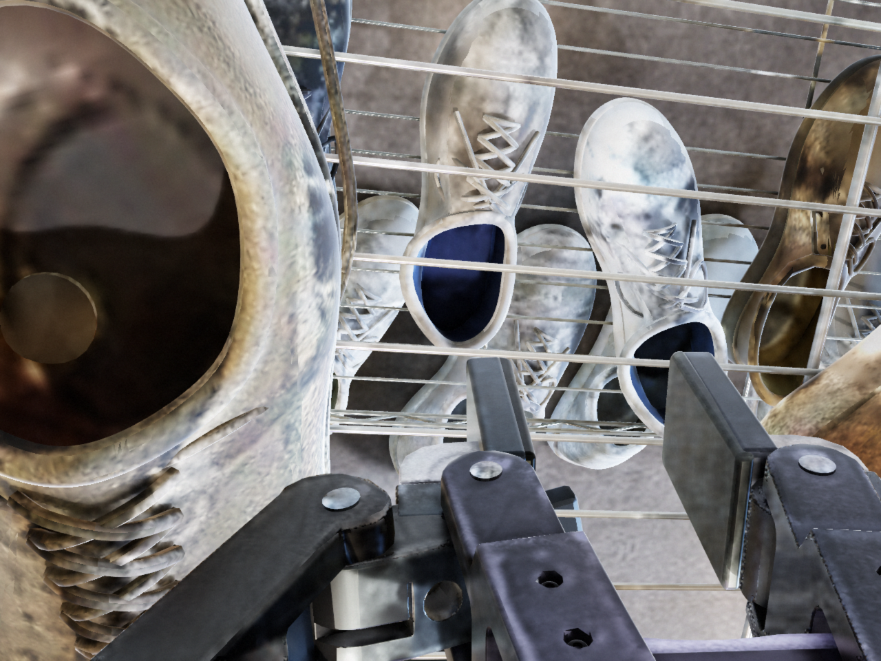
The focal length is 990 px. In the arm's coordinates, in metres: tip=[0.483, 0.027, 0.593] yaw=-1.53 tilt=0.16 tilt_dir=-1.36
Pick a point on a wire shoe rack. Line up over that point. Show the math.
Wire shoe rack: at (864, 158)
Spot straight below the gripper: (328, 100)
Offset right in the image ~ 0.152 m
Offset up in the image ~ 0.014 m (measured parallel to the ground, though from here the point appears below the landing spot)
Image right, in the arm's axes = (cos(yaw), sin(yaw)) = (cos(-1.53), sin(-1.53)) = (0.041, -0.999)
Image up, in the arm's axes = (-sin(yaw), cos(yaw)) = (0.999, 0.041)
Move = offset right * image right + offset up * image up = 0.152 * (0.041, -0.999) + 0.014 * (0.999, 0.041) = (0.020, -0.151) m
New position = tip + move = (0.483, 0.027) + (0.020, -0.151) = (0.503, -0.124) m
Distance to move = sqrt(0.020**2 + (-0.151)**2) = 0.152 m
Lined up to begin with (within 0.02 m)? 0.152 >= 0.02, so no
